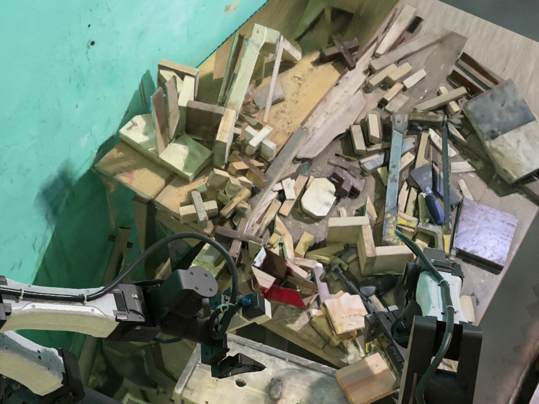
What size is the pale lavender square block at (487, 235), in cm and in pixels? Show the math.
Real size ≈ 12.2 cm
Edges: (456, 224), (510, 244)
Size in pixels = √((510 - 456)² + (244 - 224)²) = 58 px
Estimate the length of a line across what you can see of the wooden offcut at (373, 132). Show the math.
Real size ≈ 7.3 cm
Edges: (371, 114), (375, 144)
Size in pixels = √((375 - 371)² + (144 - 114)²) = 30 px
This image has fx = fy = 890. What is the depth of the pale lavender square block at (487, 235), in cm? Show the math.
Distance from the camera = focal length × real size / size in pixels = 890 × 12.2 / 58 = 187.2 cm
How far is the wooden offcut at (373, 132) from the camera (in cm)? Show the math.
Distance from the camera = focal length × real size / size in pixels = 890 × 7.3 / 30 = 216.6 cm
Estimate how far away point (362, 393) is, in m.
1.549
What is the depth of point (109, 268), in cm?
218.7
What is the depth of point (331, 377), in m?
1.587
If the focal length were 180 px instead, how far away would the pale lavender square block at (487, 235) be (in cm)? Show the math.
Distance from the camera = focal length × real size / size in pixels = 180 × 12.2 / 58 = 37.9 cm
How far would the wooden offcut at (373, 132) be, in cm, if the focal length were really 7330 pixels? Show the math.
Distance from the camera = focal length × real size / size in pixels = 7330 × 7.3 / 30 = 1783.6 cm
